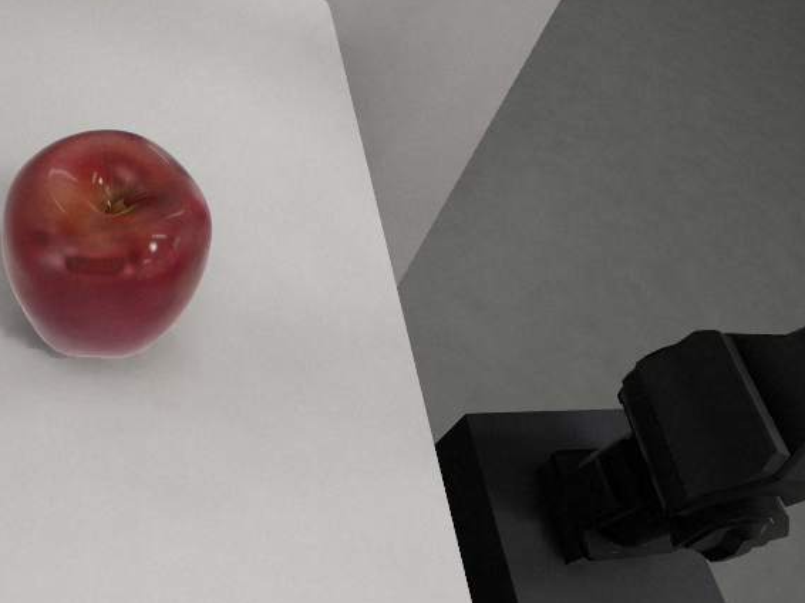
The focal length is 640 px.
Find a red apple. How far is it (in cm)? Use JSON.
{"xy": [66, 235], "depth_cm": 20.5}
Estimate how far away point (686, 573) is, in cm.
39.9
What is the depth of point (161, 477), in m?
0.249
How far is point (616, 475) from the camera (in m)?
0.345
